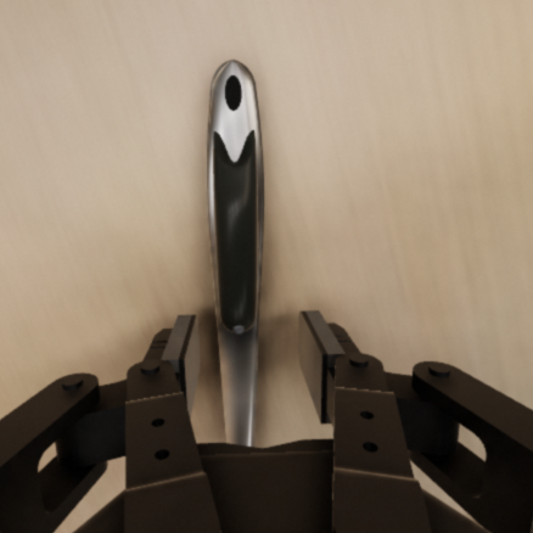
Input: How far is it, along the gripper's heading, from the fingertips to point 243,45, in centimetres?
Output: 1.8 centimetres.
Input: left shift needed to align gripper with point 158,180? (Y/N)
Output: Y.
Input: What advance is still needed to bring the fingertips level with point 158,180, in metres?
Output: 0.018 metres.
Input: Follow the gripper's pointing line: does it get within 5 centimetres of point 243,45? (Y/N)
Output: N.
